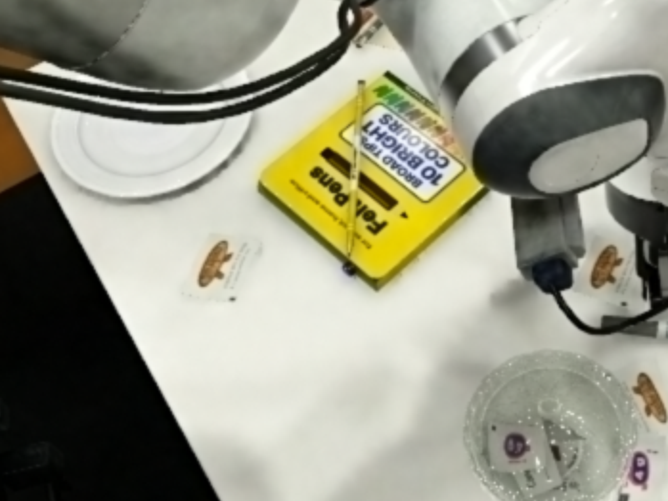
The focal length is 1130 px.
The distance from the camera to the yellow marker box at (422, 201) minus the distance to point (157, 14) comes out to 0.557 m.
Depth comparison of point (104, 50) and point (175, 280): the farther is point (175, 280).
Point (90, 236) has a depth from the camera of 1.046 m.
The distance between the lens and point (303, 293) is 0.975 m.
The distance from the camera to point (443, 96) comes out to 0.610 m.
